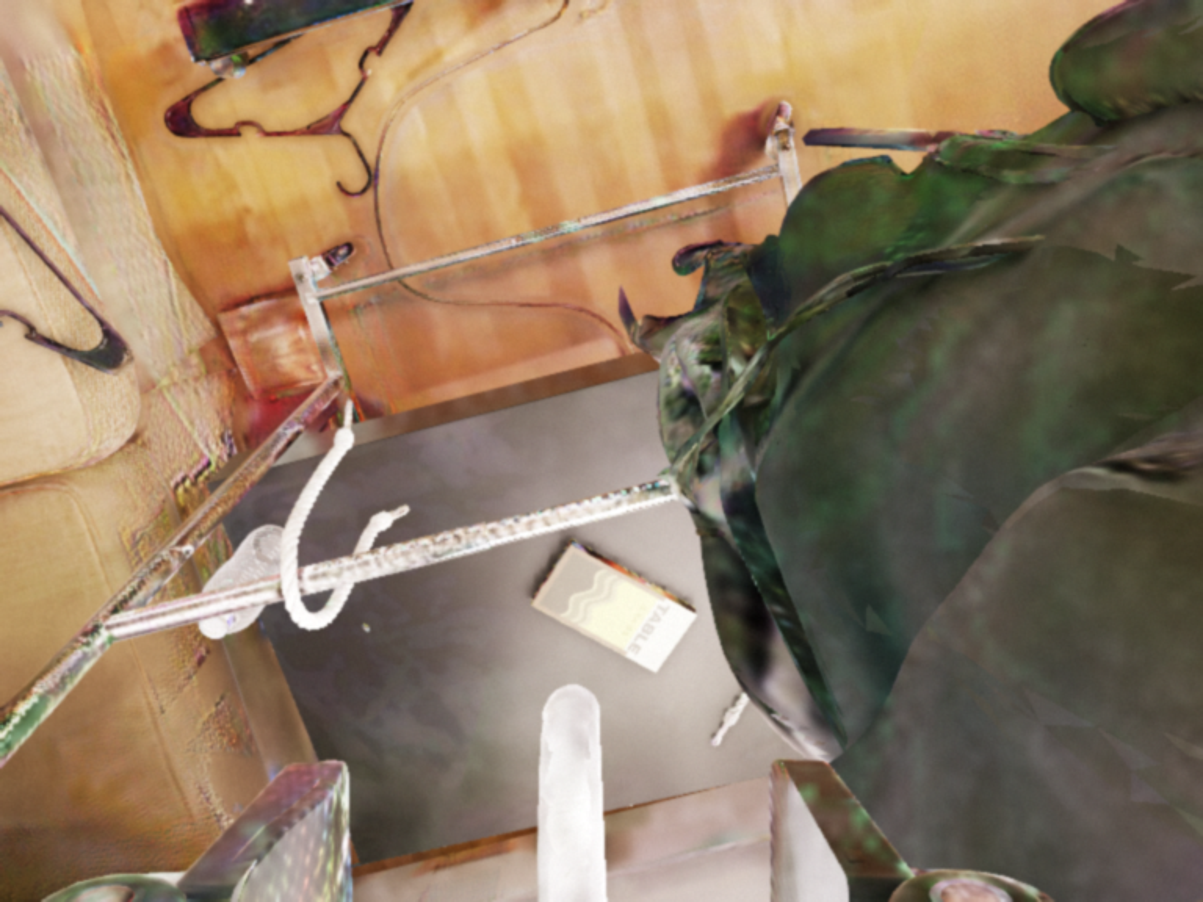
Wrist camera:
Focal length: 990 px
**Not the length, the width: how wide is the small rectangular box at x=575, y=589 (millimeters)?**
To fit around the small rectangular box at x=575, y=589, the fingers should spread 95 mm.

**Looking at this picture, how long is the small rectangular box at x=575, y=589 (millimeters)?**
In the real world, the longest dimension of the small rectangular box at x=575, y=589 is about 179 mm.

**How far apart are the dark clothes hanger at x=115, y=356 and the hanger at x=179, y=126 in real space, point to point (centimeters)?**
The estimated distance from the hanger at x=179, y=126 to the dark clothes hanger at x=115, y=356 is 50.8 cm.

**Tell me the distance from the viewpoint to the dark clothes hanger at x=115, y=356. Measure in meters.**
The camera is separated from the dark clothes hanger at x=115, y=356 by 1.104 m.

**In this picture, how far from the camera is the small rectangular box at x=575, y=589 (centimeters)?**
The estimated depth of the small rectangular box at x=575, y=589 from the camera is 117.2 cm.

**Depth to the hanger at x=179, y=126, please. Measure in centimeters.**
Looking through the camera, the hanger at x=179, y=126 is about 144.6 cm away.

